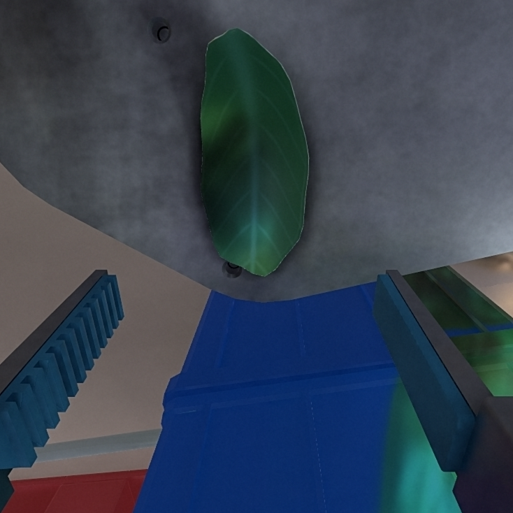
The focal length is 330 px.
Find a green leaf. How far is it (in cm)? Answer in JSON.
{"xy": [239, 148], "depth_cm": 17.9}
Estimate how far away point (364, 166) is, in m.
0.189
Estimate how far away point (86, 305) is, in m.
0.090
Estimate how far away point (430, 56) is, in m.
0.173
